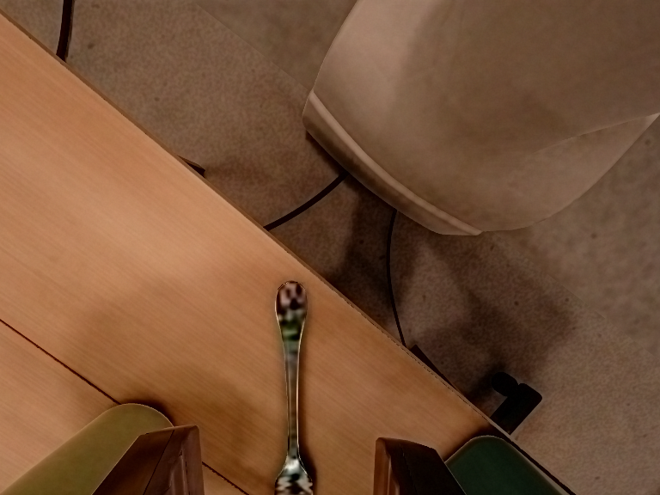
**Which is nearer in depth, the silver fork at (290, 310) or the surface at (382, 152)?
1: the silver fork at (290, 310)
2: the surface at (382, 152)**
1

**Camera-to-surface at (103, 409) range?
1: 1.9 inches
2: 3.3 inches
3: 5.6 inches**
3

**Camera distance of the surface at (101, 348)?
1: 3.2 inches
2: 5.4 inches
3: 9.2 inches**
2

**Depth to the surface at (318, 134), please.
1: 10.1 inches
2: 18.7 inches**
2

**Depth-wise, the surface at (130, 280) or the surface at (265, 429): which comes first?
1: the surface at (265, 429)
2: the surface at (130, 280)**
2

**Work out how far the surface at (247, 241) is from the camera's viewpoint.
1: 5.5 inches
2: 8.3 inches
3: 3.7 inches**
1

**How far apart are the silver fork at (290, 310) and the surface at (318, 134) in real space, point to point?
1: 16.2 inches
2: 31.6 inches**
1

